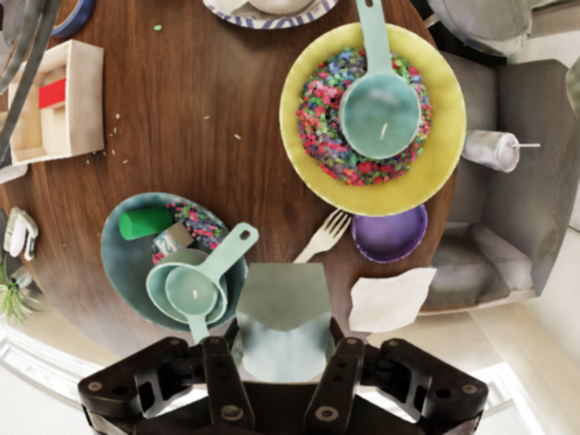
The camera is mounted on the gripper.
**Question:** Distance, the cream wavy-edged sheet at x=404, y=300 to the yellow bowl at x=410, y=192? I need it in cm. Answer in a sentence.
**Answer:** A straight line from the cream wavy-edged sheet at x=404, y=300 to the yellow bowl at x=410, y=192 would be 18.9 cm long.

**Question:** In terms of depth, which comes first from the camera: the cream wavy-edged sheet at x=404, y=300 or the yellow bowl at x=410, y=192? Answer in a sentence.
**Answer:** Of the cream wavy-edged sheet at x=404, y=300 and the yellow bowl at x=410, y=192, nearest the camera position is the yellow bowl.

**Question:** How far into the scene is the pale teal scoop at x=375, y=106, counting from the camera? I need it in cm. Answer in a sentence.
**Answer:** Along the camera's viewing axis, the pale teal scoop at x=375, y=106 is 23.7 cm out.

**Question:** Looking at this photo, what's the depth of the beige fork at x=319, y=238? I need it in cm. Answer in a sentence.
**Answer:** From where the picture was taken, the beige fork at x=319, y=238 is about 30.3 cm away.

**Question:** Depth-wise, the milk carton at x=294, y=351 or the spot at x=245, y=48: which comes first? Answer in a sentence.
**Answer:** Of the milk carton at x=294, y=351 and the spot at x=245, y=48, the one in front from the camera's view is the milk carton at x=294, y=351.

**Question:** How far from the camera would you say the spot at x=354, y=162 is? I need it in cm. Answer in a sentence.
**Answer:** In camera coordinates, the spot at x=354, y=162 has a depth of 24.9 cm.

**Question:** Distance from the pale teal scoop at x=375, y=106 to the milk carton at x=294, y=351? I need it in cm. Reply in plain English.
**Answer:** Straight-line distance, the milk carton at x=294, y=351 to the pale teal scoop at x=375, y=106: 22.6 cm.

